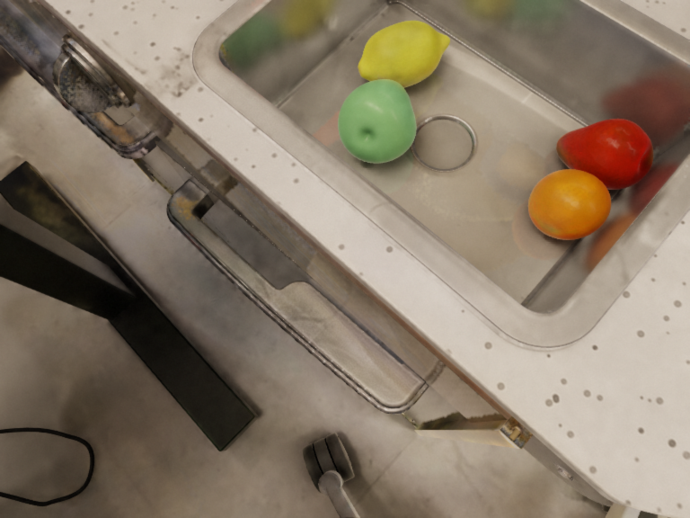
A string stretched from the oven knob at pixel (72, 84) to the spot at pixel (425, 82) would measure 0.235 meters.
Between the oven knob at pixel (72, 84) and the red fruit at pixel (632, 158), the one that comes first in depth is the red fruit.
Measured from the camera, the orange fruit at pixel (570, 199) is 0.274 meters away.
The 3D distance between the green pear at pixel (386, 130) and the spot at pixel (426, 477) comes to 0.580 meters.
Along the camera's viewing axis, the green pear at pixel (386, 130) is 0.292 meters out.
